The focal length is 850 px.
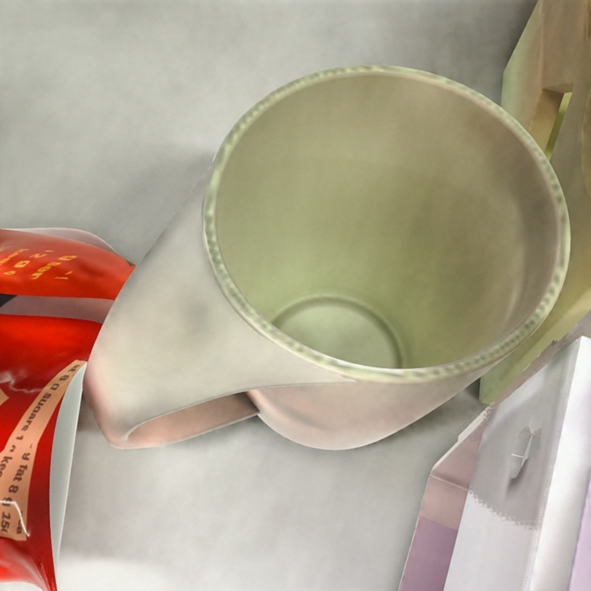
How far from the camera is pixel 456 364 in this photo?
17.7 centimetres

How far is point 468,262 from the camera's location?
9.47 inches

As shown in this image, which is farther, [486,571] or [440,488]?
[440,488]

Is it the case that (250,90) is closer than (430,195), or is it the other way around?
(430,195)

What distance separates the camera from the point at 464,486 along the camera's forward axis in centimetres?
26.8

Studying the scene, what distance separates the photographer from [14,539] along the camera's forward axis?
18.5cm

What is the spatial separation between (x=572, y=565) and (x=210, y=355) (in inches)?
3.40

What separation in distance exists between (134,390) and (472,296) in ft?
0.34

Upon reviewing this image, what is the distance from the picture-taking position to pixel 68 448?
211 mm

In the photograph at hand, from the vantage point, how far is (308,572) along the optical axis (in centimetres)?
25.5

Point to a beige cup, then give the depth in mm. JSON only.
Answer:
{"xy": [374, 172], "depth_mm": 240}

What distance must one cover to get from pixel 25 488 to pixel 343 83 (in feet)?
0.40

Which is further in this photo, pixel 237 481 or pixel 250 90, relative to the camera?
pixel 250 90

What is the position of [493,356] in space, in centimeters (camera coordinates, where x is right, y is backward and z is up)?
(4.2, -17.9, -1.3)

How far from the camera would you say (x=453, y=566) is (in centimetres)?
17.0

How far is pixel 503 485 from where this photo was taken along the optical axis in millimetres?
156

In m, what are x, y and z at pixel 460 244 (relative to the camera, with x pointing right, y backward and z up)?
(0.047, -0.242, 0.015)

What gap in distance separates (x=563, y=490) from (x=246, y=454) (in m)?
0.15
